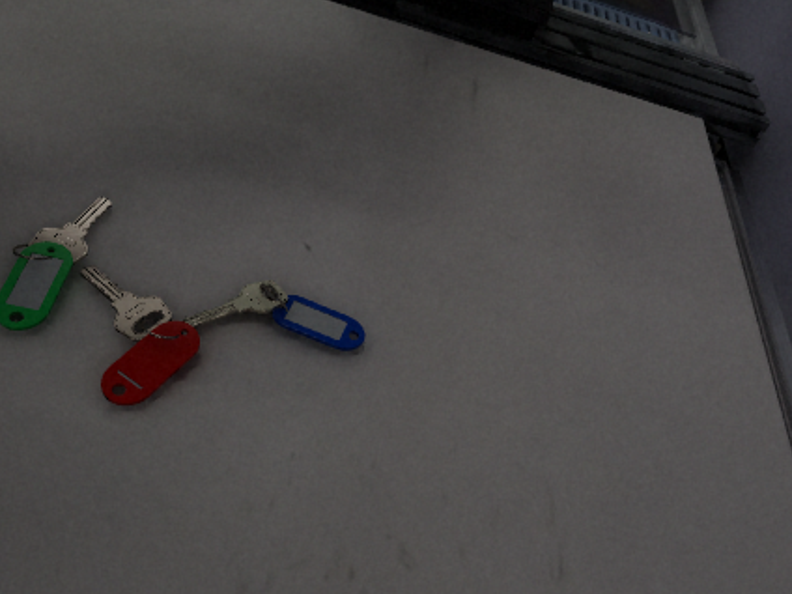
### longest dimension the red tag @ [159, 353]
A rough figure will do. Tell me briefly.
around 5 cm

